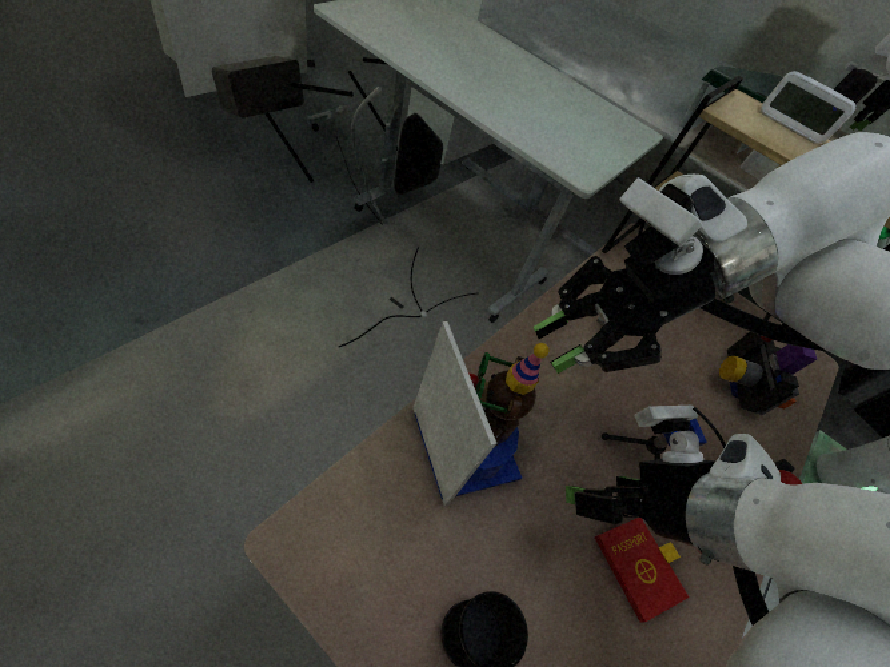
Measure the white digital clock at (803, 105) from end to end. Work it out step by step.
Physical span ~ 13.3 cm
Edges: (774, 89), (840, 126)
Span in the image = sqrt((840 - 774)**2 + (126 - 89)**2) = 76 px
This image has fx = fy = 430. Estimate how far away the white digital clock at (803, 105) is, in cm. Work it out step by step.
Distance from the camera = focal length * physical span / span in the image = 430 * 13.3 / 76 = 75.2 cm
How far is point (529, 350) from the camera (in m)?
0.850
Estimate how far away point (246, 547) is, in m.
0.563
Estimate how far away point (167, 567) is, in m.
1.263
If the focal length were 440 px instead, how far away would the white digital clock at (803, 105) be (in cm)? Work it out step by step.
Distance from the camera = focal length * physical span / span in the image = 440 * 13.3 / 76 = 77.0 cm
